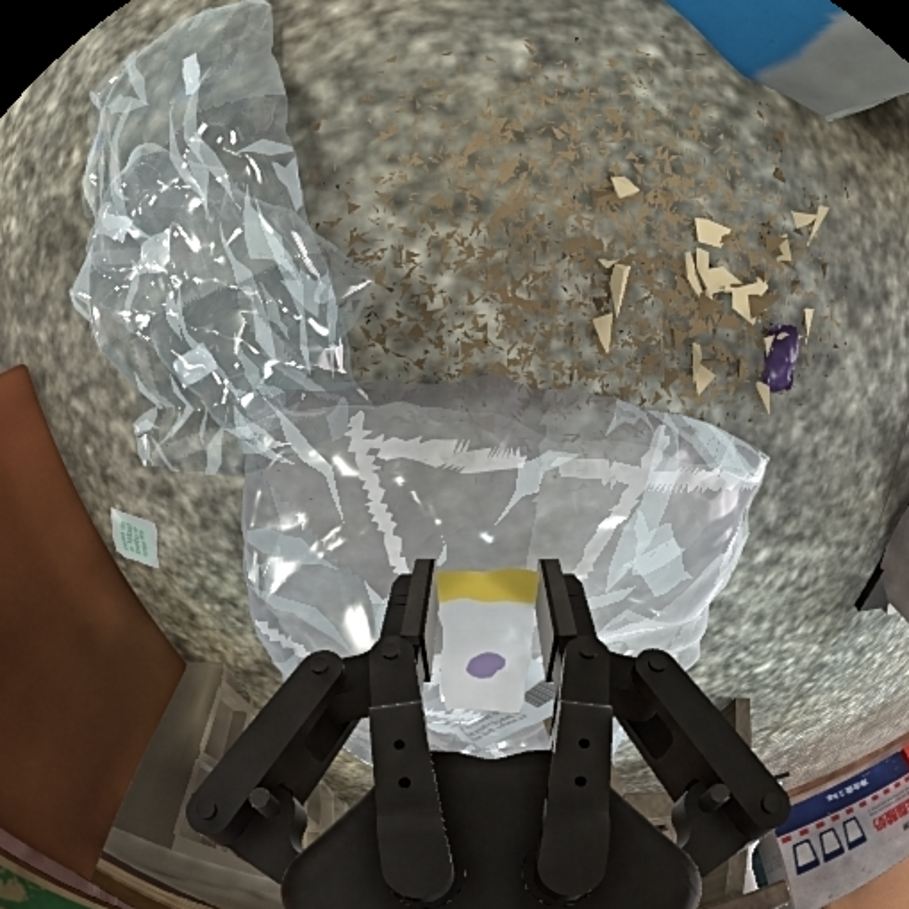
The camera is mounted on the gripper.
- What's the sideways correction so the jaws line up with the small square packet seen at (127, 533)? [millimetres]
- Left: 256 mm.
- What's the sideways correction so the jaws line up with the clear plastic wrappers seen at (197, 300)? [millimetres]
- Left: 129 mm.
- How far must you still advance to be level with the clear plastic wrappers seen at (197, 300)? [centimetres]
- Approximately 6.7 cm.
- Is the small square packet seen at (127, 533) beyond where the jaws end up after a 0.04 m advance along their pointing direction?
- Yes.
